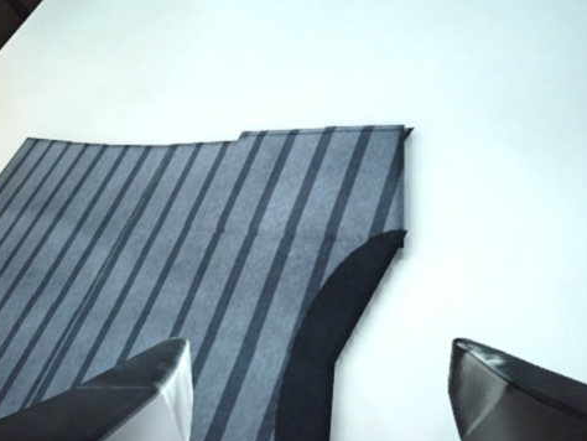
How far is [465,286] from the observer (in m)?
0.278

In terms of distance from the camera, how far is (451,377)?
81mm

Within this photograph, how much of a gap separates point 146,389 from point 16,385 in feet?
1.181

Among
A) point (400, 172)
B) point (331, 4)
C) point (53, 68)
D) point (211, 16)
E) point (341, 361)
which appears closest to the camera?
point (341, 361)

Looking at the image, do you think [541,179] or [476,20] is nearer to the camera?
[541,179]

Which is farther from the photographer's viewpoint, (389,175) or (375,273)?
(389,175)

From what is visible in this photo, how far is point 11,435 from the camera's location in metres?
0.043

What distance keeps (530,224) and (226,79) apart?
277 mm

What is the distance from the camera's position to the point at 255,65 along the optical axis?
46.0cm

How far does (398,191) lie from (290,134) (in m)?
0.096

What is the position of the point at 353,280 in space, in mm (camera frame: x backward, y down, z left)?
(-299, 31, -31)

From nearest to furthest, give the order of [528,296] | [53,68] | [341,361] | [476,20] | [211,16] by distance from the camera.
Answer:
[528,296] → [341,361] → [476,20] → [211,16] → [53,68]

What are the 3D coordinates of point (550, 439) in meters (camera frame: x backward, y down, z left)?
(-0.055, 0.020, -0.024)

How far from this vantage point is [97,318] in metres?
0.365

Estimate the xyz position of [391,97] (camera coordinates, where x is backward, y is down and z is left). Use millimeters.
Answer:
(-372, -80, -63)

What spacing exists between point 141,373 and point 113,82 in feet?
1.756

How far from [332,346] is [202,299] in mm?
91

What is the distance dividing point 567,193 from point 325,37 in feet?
0.753

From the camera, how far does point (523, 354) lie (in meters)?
0.250

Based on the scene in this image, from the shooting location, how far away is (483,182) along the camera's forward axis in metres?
0.307

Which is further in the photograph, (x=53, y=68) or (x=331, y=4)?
(x=53, y=68)

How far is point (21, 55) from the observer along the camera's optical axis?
0.692m

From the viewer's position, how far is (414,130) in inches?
13.71
